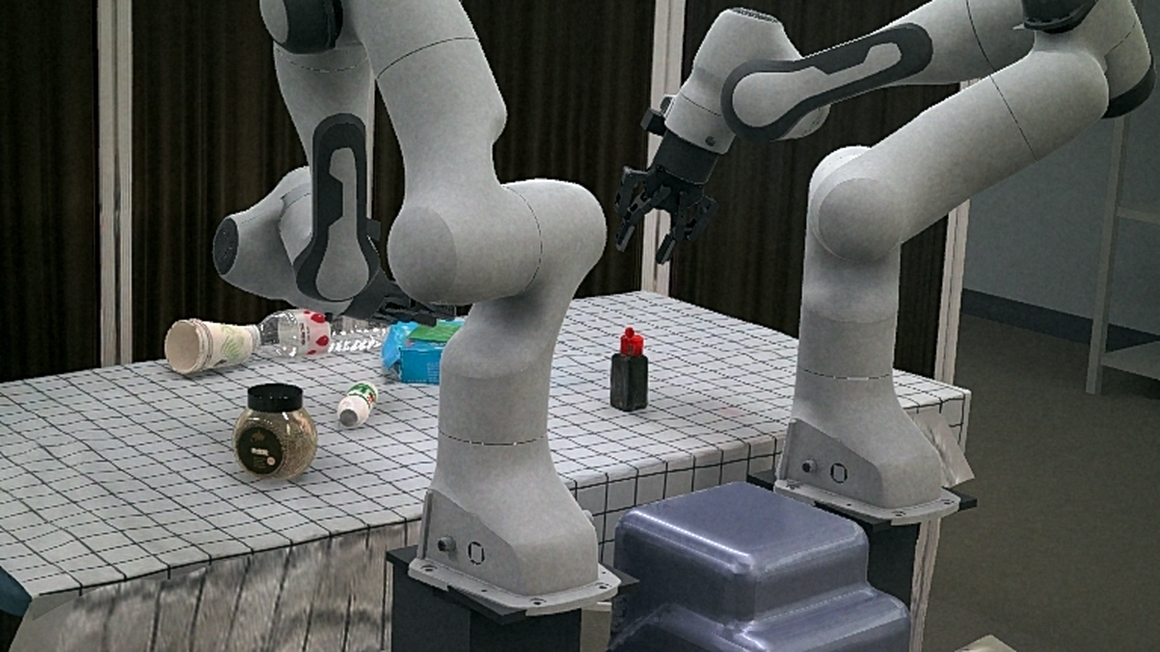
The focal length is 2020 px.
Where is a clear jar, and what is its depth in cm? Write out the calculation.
Position in the image: (265, 450)
Edges: (232, 443), (316, 443)
Apparent size = 316 - 232 = 84 px
Physical size ~ 9.4 cm
Depth = focal length * physical size / apparent size = 2020 * 9.4 / 84 = 226.0 cm
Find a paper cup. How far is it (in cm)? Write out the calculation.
Position in the image: (188, 344)
Edges: (183, 319), (183, 373)
Apparent size = 373 - 319 = 54 px
Physical size ~ 7.2 cm
Depth = focal length * physical size / apparent size = 2020 * 7.2 / 54 = 269.3 cm
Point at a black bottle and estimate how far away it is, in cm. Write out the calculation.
Position in the image: (633, 384)
Edges: (629, 344), (629, 412)
Apparent size = 412 - 344 = 68 px
Physical size ~ 8.8 cm
Depth = focal length * physical size / apparent size = 2020 * 8.8 / 68 = 261.4 cm
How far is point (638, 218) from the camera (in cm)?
258.6
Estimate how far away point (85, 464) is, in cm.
230.2
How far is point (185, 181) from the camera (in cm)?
315.4
